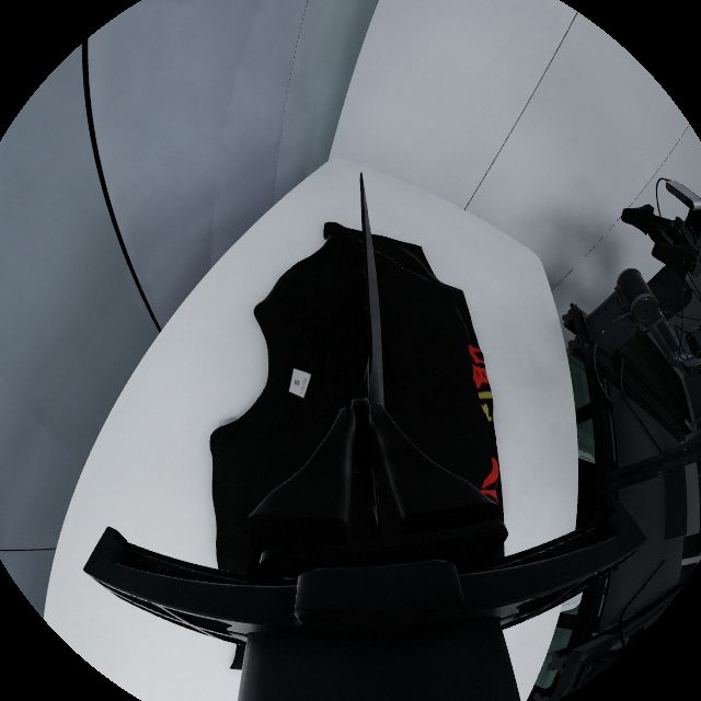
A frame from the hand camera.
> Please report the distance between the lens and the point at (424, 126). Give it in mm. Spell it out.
Five hundred three millimetres
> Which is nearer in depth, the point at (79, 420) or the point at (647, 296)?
The point at (79, 420)
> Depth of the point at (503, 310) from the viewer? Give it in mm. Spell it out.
Four hundred thirty millimetres
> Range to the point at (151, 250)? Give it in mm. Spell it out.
Two hundred sixty-five millimetres
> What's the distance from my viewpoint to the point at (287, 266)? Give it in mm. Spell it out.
Three hundred fifty-one millimetres
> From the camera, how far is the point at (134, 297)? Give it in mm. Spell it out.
Two hundred sixty-eight millimetres
